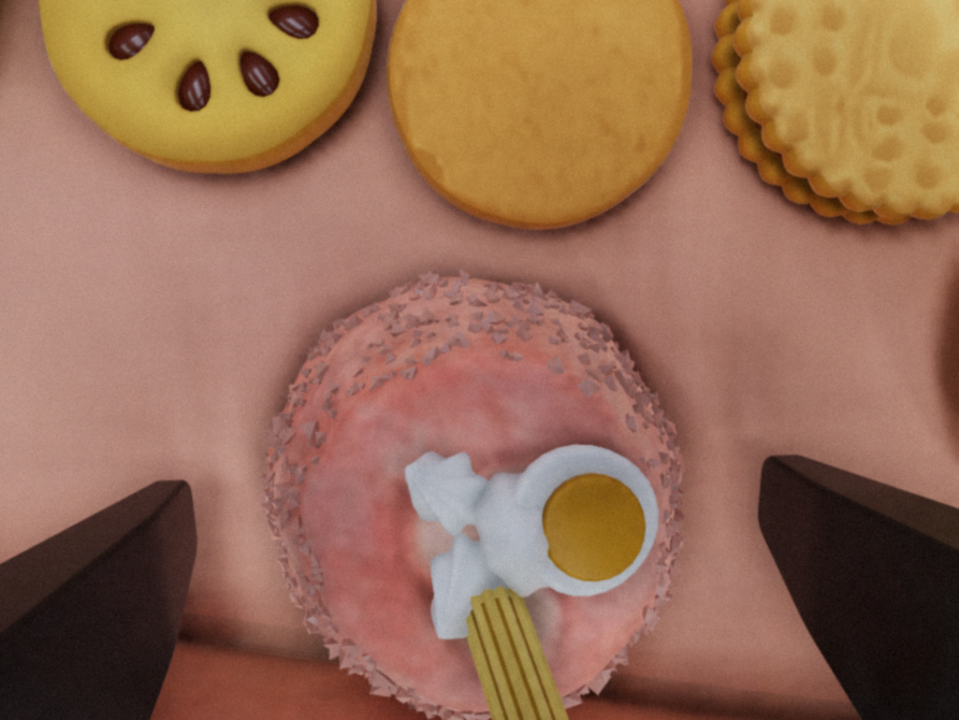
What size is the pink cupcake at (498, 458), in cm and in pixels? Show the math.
True size ≈ 5.4 cm
Opposite edges: (371, 683), (585, 306)
Size in pixels = √((585 − 371)² + (683 − 306)²) = 434 px
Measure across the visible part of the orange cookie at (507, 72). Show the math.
True size ≈ 4.2 cm
Opposite edges: (386, 72), (691, 72)
Size in pixels = 691 − 386 = 305 px
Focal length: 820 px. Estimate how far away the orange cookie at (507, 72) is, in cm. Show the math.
Depth = focal length × true size / size in pixels = 820 × 4.2 / 305 = 11.3 cm
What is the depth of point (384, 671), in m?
0.092
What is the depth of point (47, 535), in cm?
12.0
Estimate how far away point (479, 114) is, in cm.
11.2
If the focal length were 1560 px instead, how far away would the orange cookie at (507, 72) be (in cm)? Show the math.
Depth = focal length × true size / size in pixels = 1560 × 4.2 / 305 = 21.5 cm
